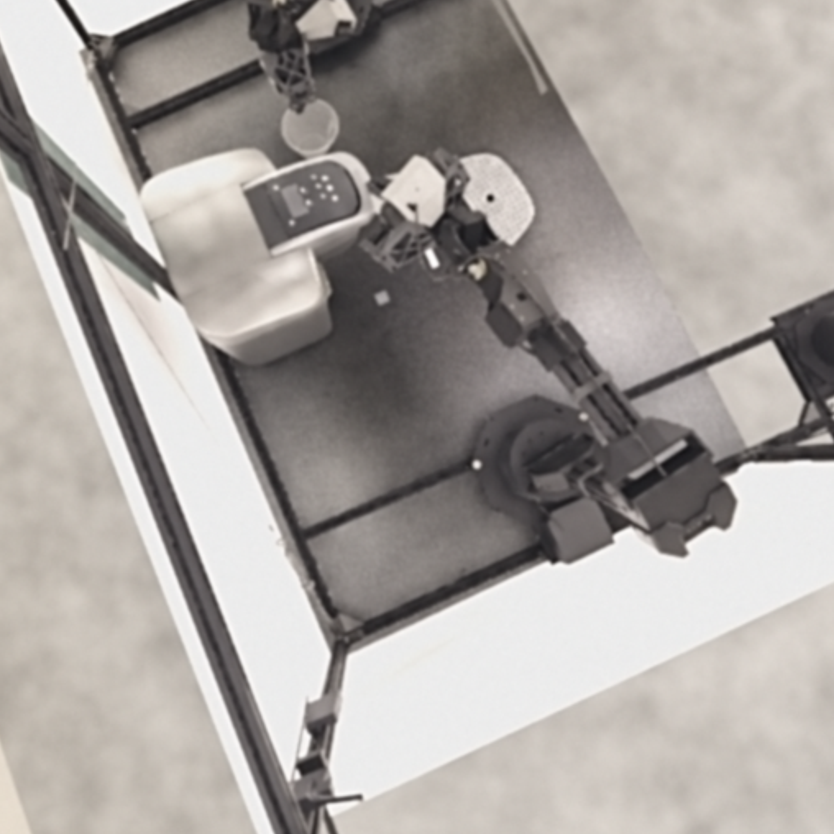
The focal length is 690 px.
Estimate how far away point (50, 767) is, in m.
1.876
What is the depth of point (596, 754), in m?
1.787
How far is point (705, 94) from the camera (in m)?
1.973
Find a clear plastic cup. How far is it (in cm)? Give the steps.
Location: (312, 143)
Endpoints: (293, 148), (326, 105)
Span in pixels = √((326 − 293)² + (148 − 105)²) = 54 px
Real span ≈ 9.7 cm
Distance from the camera = focal length × real span ÷ span in pixels = 690 × 9.7 ÷ 54 = 123.9 cm
